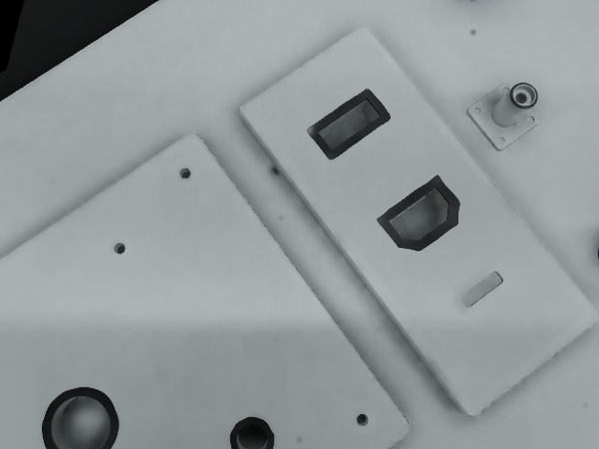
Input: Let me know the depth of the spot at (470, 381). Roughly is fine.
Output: 17cm
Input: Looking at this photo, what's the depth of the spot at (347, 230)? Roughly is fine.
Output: 18cm
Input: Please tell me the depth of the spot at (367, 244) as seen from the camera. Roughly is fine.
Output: 18cm
